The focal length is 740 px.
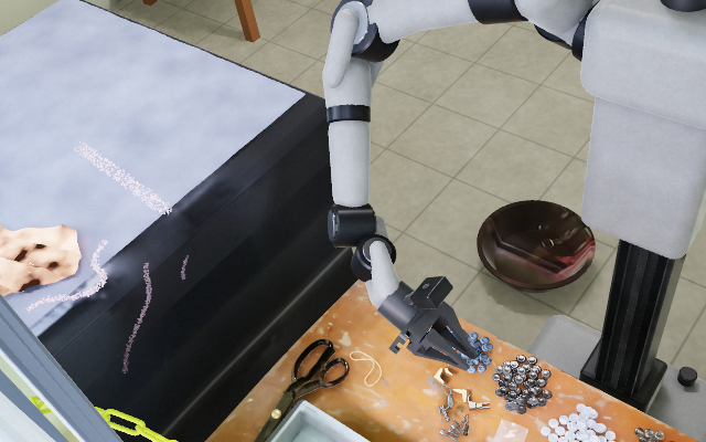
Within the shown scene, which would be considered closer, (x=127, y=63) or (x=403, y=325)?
(x=403, y=325)

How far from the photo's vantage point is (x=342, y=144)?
1.05 metres

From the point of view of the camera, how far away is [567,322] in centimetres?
189.0

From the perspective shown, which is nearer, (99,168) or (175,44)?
(99,168)

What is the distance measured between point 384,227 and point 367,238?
4.2 centimetres

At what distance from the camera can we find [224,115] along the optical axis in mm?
1415

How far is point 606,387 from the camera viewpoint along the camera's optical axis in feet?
5.48

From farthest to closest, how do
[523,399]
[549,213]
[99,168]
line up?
1. [549,213]
2. [99,168]
3. [523,399]

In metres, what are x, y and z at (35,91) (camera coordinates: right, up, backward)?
(-0.673, 0.275, -1.561)

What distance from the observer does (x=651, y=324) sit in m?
1.45

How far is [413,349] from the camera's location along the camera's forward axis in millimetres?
1027

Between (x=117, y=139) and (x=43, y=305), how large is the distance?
15.27 inches

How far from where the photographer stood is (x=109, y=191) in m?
1.31

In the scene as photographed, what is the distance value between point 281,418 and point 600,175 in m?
0.61

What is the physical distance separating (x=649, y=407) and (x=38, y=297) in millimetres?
1316

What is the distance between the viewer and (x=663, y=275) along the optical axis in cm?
132.1

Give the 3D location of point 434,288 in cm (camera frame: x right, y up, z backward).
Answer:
(10.3, -8.6, -93.2)
